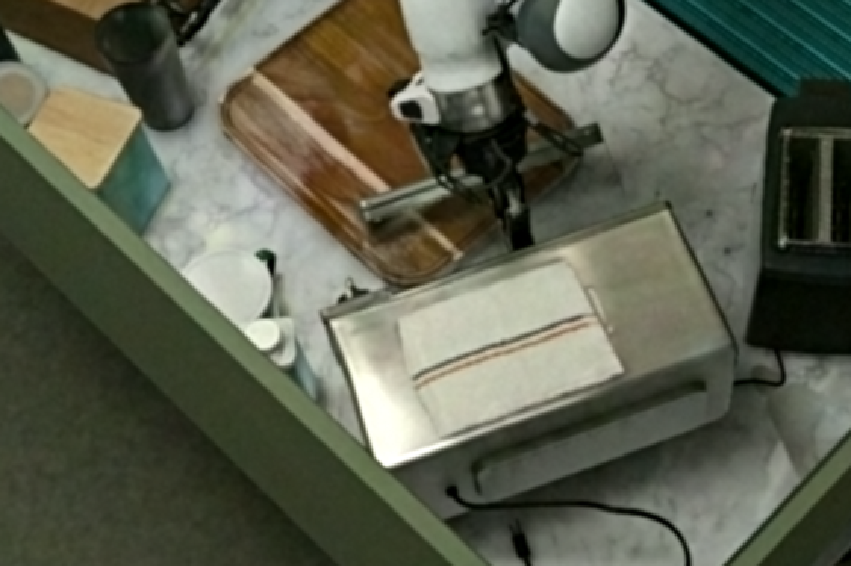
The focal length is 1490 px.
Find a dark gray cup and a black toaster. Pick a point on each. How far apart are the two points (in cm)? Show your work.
Dark gray cup: at (165, 102), depth ≈ 182.5 cm
Black toaster: at (807, 250), depth ≈ 154.3 cm
Gap in the image plane ≈ 75.8 cm
Depth gap = 182.5 - 154.3 = 28.2 cm
Distance = sqrt(gap in the image plane^2 + depth gap^2) = sqrt(75.8^2 + 28.2^2) = 80.9 cm
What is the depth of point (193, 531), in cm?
258.3
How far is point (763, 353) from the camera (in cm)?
170.1
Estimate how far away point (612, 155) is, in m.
1.83
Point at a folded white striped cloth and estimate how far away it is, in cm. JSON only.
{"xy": [551, 339], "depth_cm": 148.7}
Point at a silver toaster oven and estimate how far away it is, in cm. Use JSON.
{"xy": [573, 215], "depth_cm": 174.2}
